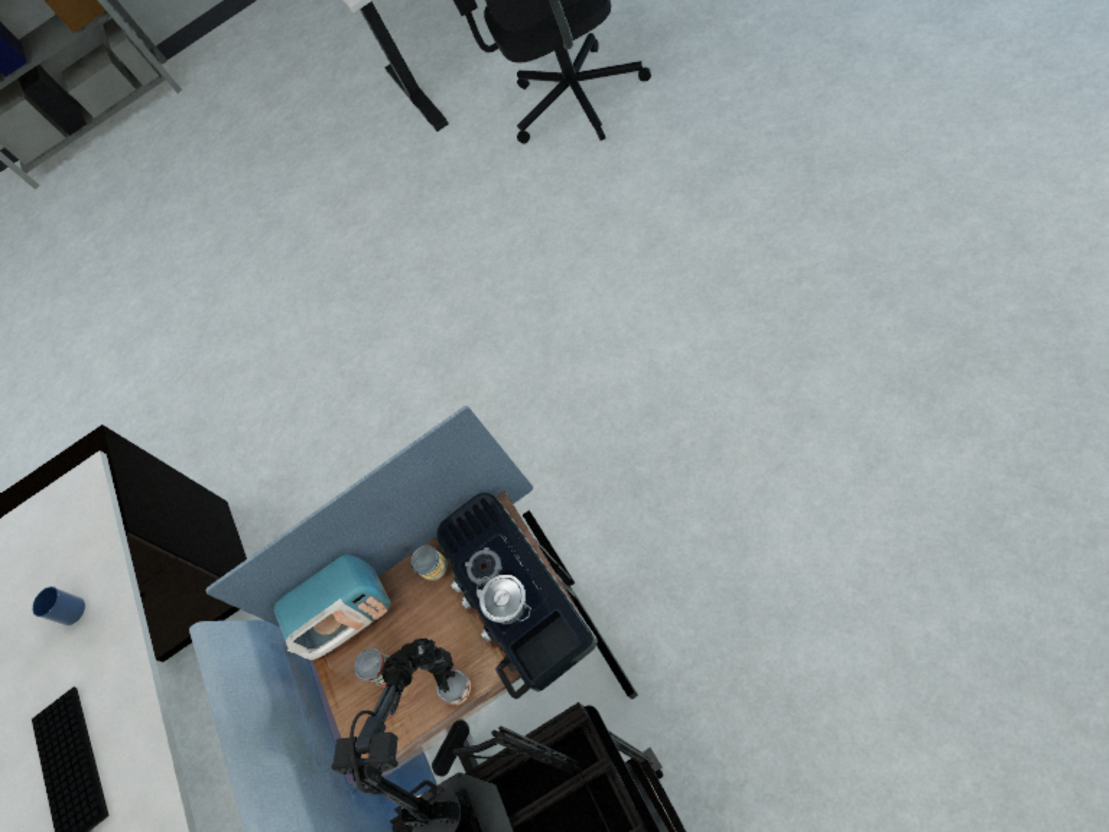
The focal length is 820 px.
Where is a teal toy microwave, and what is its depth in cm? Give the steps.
Pixel: (331, 590)
Opposite edges: (284, 639), (376, 575)
Apparent size = sqrt((376 - 284)^2 + (639 - 575)^2) = 112 px
Real size ≈ 23.4 cm
Distance = focal length * real size / apparent size = 820 * 23.4 / 112 = 171.3 cm
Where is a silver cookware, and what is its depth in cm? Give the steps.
Pixel: (510, 597)
Opposite edges: (501, 574), (501, 622)
Apparent size = 622 - 574 = 48 px
Real size ≈ 10.1 cm
Distance = focal length * real size / apparent size = 820 * 10.1 / 48 = 172.5 cm
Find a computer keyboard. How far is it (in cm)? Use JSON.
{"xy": [75, 757], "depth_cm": 195.1}
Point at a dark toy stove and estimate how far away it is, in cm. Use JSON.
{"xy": [475, 536], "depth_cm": 186.9}
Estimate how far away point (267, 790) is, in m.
1.677
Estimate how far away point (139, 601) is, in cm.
216.7
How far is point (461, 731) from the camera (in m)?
1.356
